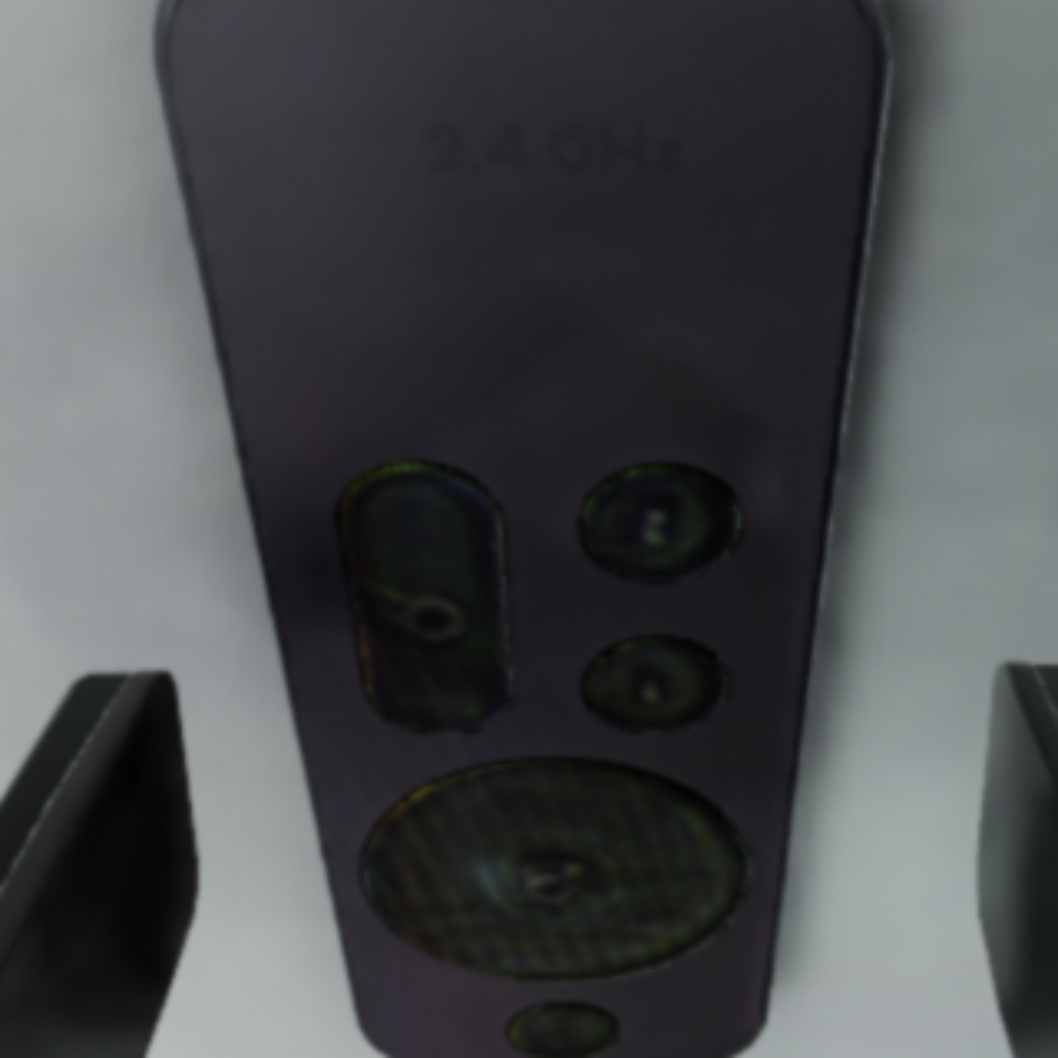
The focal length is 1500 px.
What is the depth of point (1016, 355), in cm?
11.8
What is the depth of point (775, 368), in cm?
10.9
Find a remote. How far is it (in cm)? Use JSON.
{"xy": [616, 325], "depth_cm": 10.6}
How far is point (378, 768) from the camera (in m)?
0.138
